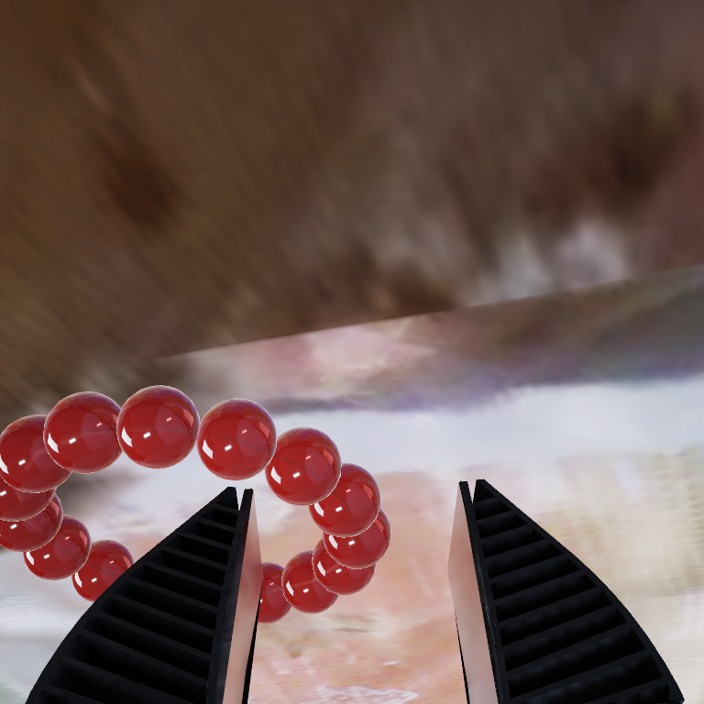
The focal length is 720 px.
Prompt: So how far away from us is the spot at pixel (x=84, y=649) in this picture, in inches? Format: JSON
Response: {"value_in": 4.1}

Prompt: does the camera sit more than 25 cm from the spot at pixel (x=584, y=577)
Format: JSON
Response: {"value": false}

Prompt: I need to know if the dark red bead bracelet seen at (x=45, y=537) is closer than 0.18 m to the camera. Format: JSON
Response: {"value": true}

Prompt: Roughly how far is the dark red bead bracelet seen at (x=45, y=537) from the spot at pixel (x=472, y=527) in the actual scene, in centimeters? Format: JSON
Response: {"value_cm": 8.0}

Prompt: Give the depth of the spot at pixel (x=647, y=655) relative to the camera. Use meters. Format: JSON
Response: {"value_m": 0.098}

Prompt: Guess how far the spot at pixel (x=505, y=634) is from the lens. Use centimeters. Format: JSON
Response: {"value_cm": 10.4}

